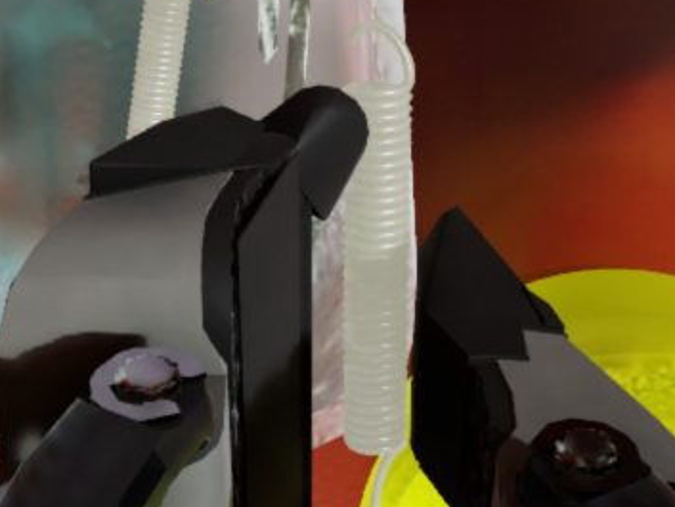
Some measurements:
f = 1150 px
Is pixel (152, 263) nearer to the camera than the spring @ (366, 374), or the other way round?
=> pixel (152, 263)
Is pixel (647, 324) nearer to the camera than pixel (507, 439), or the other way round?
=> pixel (507, 439)
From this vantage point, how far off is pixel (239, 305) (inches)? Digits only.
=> 4.1
